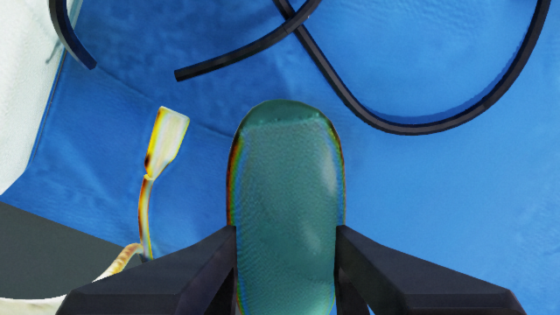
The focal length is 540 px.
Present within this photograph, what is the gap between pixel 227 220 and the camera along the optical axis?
0.511 ft

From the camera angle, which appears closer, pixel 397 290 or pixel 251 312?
pixel 397 290

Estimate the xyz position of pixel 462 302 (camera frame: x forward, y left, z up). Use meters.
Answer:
(0.083, -0.028, -0.022)

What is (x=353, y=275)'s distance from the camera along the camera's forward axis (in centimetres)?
12.5

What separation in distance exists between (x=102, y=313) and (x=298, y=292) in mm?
87

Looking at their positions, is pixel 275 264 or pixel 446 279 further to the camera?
pixel 275 264

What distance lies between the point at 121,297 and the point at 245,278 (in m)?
0.079

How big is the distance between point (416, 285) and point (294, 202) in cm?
6.3

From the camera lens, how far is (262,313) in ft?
0.540

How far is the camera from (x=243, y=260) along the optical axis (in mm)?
158

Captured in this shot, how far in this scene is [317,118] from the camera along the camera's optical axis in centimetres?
14.4

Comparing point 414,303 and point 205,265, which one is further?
point 205,265

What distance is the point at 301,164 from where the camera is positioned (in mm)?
146

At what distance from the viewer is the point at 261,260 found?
0.513 ft

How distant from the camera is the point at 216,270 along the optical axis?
0.119m

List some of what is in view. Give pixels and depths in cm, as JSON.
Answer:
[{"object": "black cord", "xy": [307, 38], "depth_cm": 16.0}, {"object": "yellowish cable", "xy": [145, 250], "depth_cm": 19.3}]

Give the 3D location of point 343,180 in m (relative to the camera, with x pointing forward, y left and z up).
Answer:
(0.150, -0.018, -0.006)

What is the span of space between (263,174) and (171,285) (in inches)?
2.42
